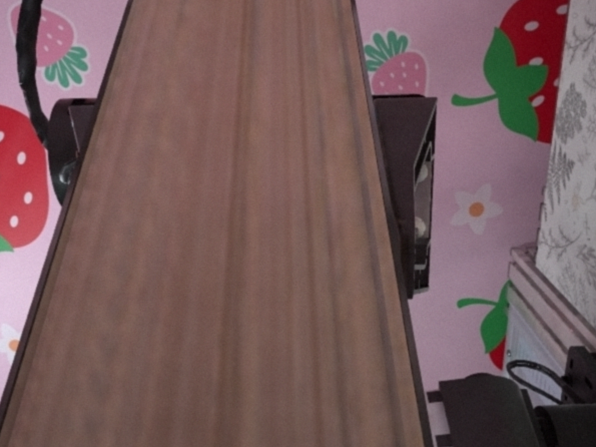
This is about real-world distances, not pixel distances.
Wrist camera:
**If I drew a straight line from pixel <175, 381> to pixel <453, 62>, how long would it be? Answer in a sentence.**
That's roughly 74.0 centimeters.

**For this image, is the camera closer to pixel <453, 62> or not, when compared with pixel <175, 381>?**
no

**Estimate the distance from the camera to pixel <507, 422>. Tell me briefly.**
47.4 centimeters.

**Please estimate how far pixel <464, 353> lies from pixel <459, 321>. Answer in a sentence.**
My estimate is 5.0 centimeters.

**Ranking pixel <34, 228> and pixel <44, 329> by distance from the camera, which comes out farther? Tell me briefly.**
Looks like pixel <34, 228>.

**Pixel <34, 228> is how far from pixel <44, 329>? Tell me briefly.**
Somewhere around 80.7 centimeters.

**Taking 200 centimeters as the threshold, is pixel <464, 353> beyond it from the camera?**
no

